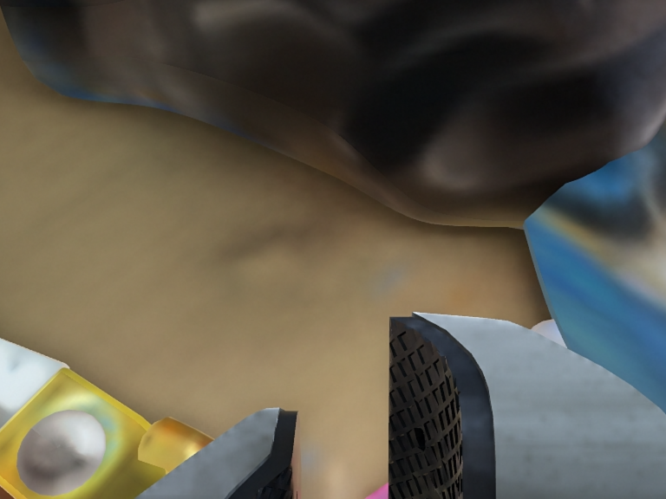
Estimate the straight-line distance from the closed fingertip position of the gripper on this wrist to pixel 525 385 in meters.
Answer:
0.049

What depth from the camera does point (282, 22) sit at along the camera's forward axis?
0.124 m

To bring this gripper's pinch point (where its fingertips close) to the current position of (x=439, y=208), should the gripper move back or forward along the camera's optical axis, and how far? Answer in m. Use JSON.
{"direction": "forward", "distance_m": 0.037}

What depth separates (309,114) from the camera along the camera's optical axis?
0.132 m

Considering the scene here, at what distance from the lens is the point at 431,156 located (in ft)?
0.411

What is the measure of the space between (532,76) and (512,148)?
1.6 cm

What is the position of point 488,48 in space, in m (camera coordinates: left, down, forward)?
(-0.027, -0.034, 0.109)

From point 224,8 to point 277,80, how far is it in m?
0.018

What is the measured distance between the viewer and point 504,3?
106mm

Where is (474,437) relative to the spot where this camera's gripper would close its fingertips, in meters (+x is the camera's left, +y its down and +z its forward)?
(-0.009, -0.013, -0.046)

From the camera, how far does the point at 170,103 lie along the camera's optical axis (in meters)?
0.161

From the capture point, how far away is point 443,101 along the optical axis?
118 mm

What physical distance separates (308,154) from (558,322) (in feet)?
0.216

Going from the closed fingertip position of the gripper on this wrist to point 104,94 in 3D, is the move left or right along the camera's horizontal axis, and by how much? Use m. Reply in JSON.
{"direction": "left", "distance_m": 0.059}

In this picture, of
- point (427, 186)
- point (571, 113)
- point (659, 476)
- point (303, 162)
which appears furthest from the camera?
point (303, 162)

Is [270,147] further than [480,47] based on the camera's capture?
Yes

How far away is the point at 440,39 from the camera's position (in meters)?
0.115

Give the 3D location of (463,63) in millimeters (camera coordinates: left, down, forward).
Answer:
(-23, -33, 113)

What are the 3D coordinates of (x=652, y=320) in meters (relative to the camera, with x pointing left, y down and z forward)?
(-0.054, 0.012, 0.106)

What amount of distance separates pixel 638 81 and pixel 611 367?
5.1 centimetres

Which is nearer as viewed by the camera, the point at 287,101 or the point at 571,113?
the point at 571,113

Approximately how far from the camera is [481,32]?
109 mm

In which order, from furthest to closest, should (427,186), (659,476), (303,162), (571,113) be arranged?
(303,162) > (427,186) > (571,113) > (659,476)

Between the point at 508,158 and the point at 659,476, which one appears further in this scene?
the point at 508,158

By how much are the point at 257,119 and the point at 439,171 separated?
0.144 ft

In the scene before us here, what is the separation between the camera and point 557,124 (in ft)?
0.363

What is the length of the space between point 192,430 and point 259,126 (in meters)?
0.070
